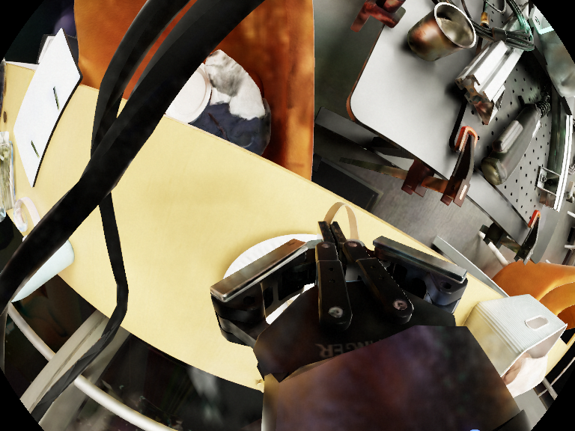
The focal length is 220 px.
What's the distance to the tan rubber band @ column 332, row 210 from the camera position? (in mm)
166 mm.
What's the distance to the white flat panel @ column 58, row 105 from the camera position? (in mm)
212 mm.
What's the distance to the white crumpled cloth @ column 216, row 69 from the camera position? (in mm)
395 mm.
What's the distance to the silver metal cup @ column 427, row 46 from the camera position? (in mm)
166 mm.
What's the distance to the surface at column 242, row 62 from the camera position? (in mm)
505 mm.
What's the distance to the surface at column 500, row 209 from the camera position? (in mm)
253 mm.
